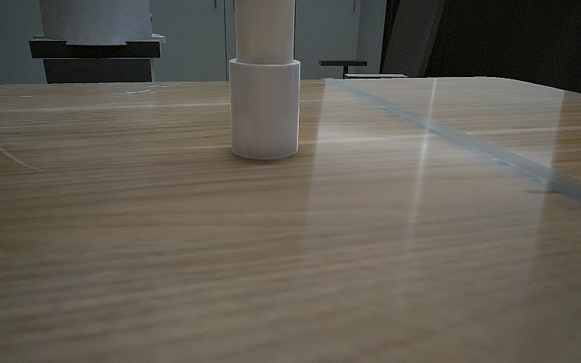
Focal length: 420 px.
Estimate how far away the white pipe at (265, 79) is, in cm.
19.5
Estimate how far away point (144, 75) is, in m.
0.613
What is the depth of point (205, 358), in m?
0.084
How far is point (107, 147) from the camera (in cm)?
21.1
